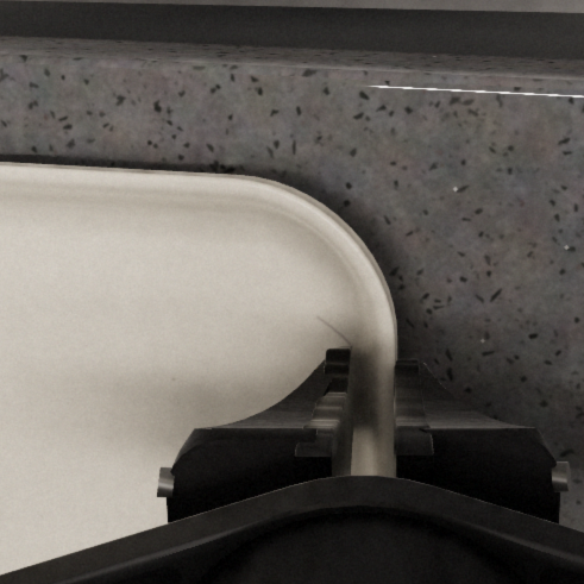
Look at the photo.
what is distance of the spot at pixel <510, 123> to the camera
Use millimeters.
approx. 198 mm

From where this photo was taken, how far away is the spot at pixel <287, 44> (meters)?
approx. 0.550 m

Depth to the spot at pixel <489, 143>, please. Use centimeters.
approx. 20.1 cm

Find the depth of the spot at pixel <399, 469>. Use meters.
approx. 0.140 m

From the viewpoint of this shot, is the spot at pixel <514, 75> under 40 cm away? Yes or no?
yes

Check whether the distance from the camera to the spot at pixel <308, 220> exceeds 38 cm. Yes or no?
no

